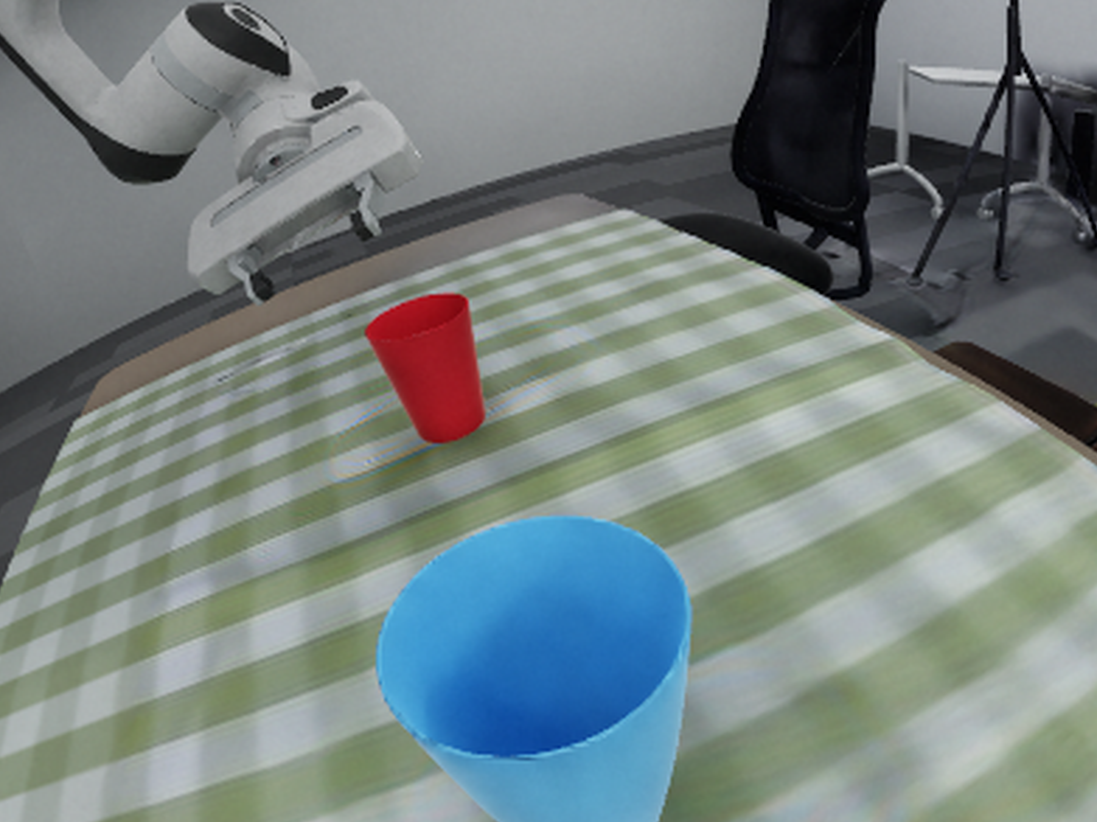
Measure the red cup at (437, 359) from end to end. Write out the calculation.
Real span ~ 9.8 cm
Edge pixels: (408, 300), (474, 431)
Span in the image = sqrt((474 - 408)**2 + (431 - 300)**2) = 147 px
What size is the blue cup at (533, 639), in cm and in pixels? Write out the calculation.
Real span ~ 8.4 cm
Edge pixels: (446, 552), (670, 777)
Span in the image = sqrt((670 - 446)**2 + (777 - 552)**2) = 317 px
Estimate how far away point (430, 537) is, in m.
0.377
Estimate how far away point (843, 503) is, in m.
0.326
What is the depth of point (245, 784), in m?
0.273
